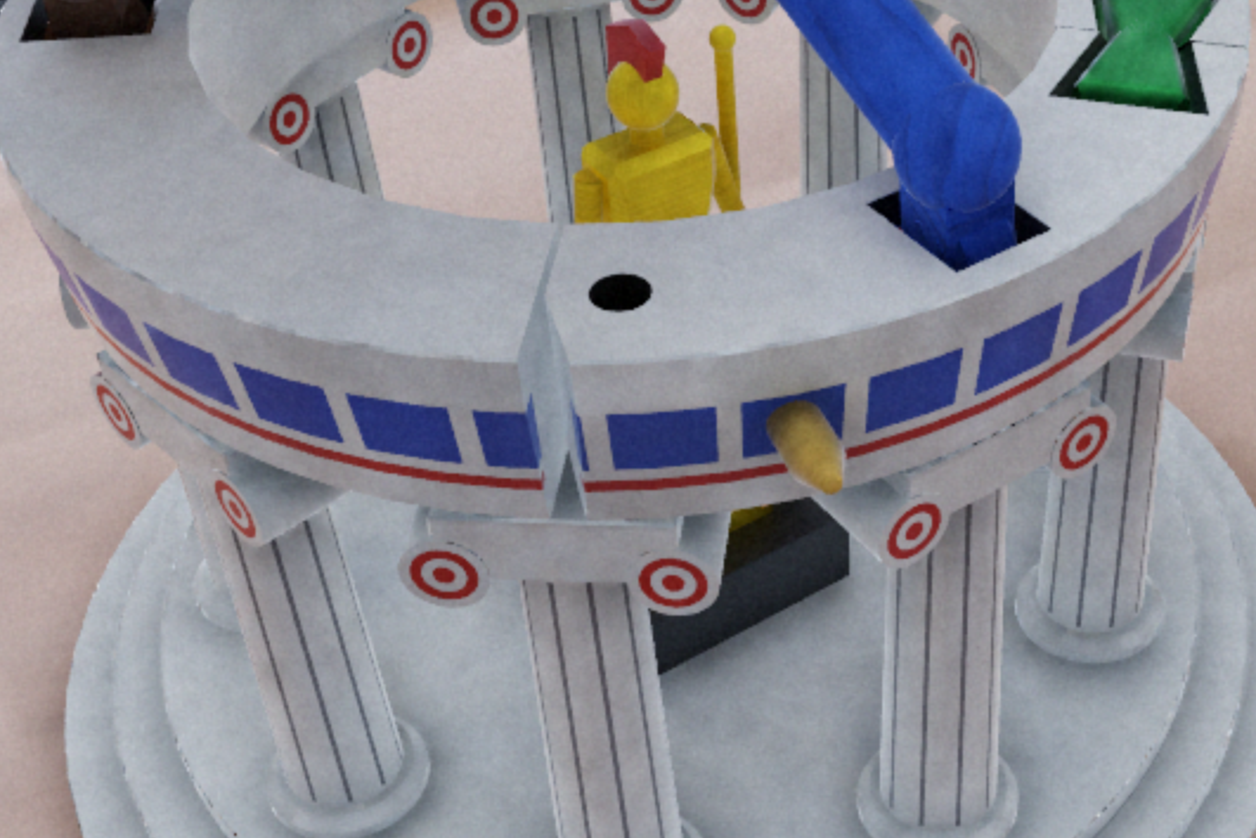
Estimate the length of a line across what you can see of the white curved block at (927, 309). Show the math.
Real span ≈ 3.7 cm
Endpoints: (873, 175), (980, 439)
Apparent span = sqrt((980 - 873)^2 + (439 - 175)^2) = 285 px
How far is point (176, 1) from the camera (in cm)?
28.3
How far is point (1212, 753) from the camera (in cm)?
34.1
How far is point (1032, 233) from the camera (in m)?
0.242
